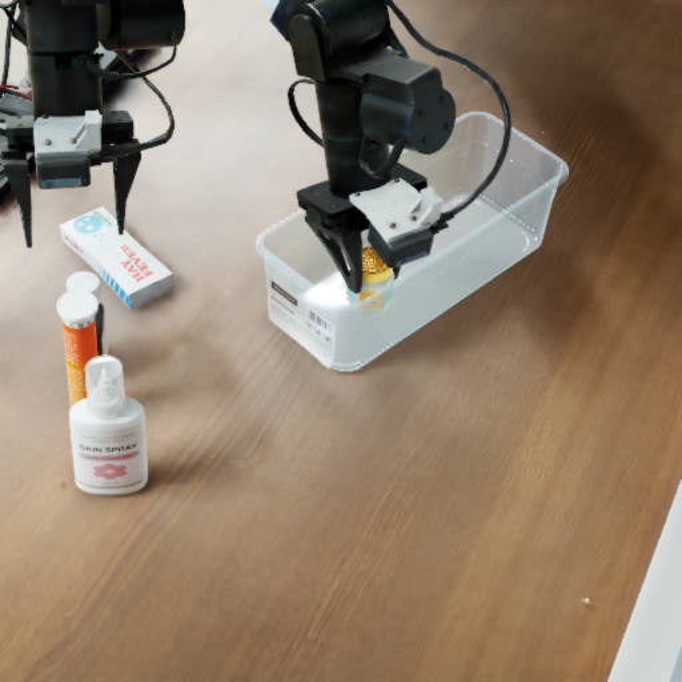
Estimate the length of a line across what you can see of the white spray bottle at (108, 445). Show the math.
True span: about 6.2 cm
Opposite edges: (71, 448), (146, 443)
Span in pixels = sqrt((146 - 71)^2 + (448 - 443)^2) = 75 px
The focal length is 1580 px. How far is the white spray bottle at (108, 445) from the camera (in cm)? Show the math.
Distance = focal length * true span / span in pixels = 1580 * 6.2 / 75 = 130.6 cm
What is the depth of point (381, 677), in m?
1.247
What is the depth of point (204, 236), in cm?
159.7
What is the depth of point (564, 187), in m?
1.686
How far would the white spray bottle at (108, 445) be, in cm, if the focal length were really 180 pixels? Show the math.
Distance = focal length * true span / span in pixels = 180 * 6.2 / 75 = 14.9 cm
